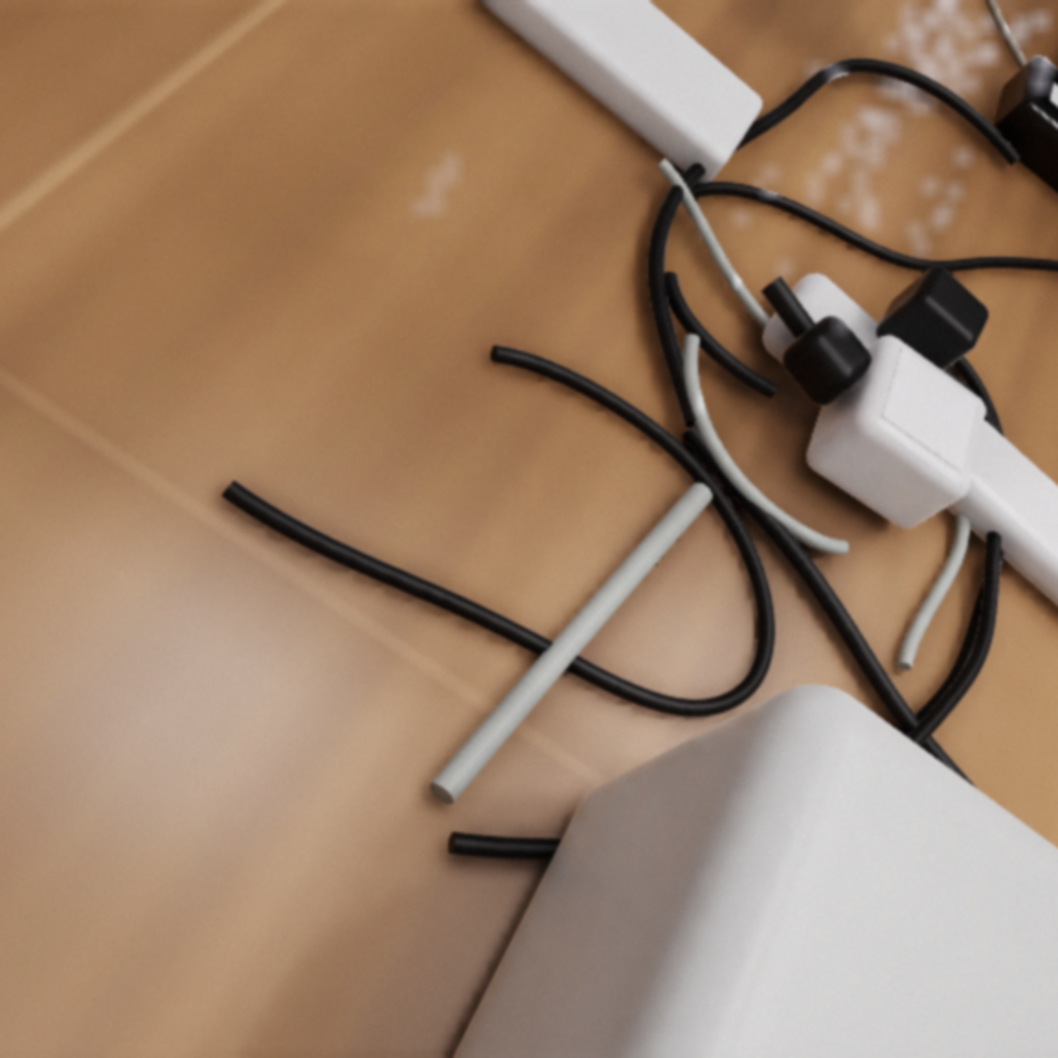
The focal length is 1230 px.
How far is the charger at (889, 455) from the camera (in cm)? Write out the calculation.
Actual size ≈ 7.4 cm
Edge pixels: (857, 499), (948, 374)
Apparent size = √((948 - 857)² + (499 - 374)²) = 155 px
Depth = focal length × actual size / apparent size = 1230 × 7.4 / 155 = 58.7 cm
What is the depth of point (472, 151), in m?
0.576
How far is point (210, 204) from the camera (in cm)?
49.3
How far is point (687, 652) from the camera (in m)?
0.527
